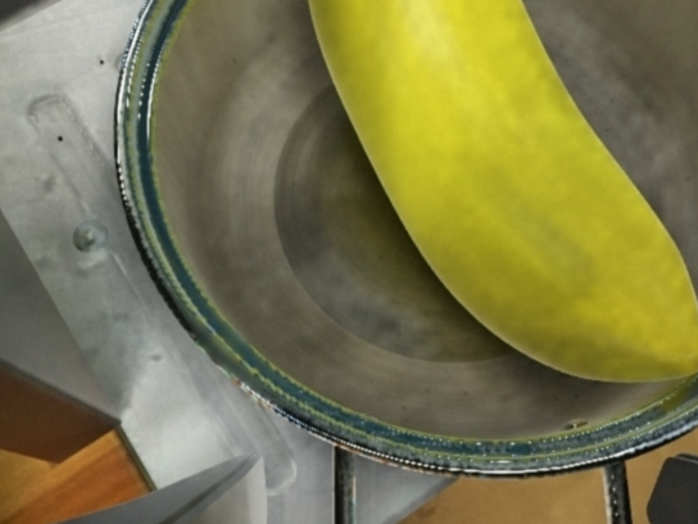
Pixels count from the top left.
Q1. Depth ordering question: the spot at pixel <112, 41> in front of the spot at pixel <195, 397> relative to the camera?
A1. no

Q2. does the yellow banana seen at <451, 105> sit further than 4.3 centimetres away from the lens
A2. yes

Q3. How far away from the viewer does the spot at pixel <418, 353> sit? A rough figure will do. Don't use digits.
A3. twelve centimetres

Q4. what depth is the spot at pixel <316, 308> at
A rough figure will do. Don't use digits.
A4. twelve centimetres

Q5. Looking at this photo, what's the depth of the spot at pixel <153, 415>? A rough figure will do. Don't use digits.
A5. eleven centimetres

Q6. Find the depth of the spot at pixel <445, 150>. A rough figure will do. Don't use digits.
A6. ten centimetres

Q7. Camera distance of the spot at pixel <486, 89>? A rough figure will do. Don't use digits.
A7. ten centimetres

